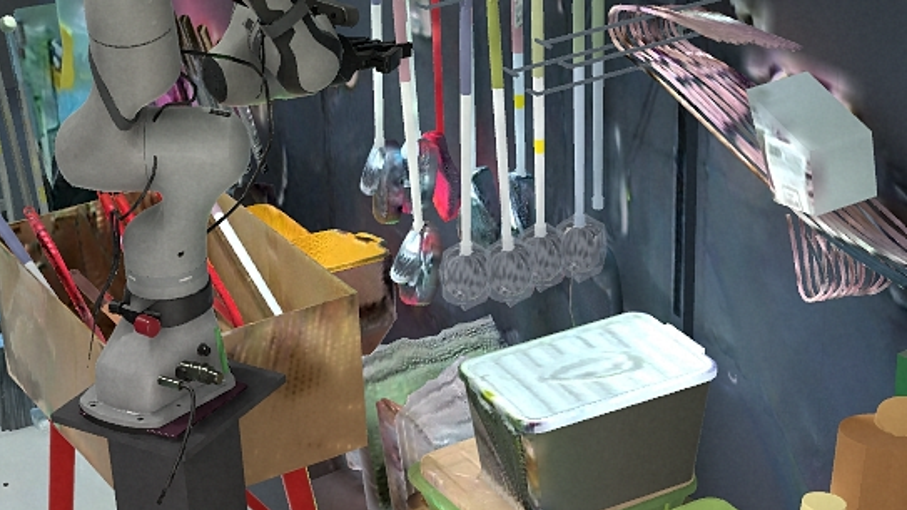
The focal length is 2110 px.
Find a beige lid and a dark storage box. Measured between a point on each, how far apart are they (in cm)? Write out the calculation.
Beige lid: at (443, 469), depth: about 328.6 cm
Dark storage box: at (516, 470), depth: about 310.4 cm
Difference across the image: about 10.2 cm
Depth difference = 328.6 - 310.4 = 18.2 cm
Distance = sqrt(difference across the image^2 + depth difference^2) = sqrt(10.2^2 + 18.2^2) = 20.9 cm
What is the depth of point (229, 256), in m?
3.62
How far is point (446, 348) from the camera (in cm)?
367.6
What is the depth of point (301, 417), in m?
3.25
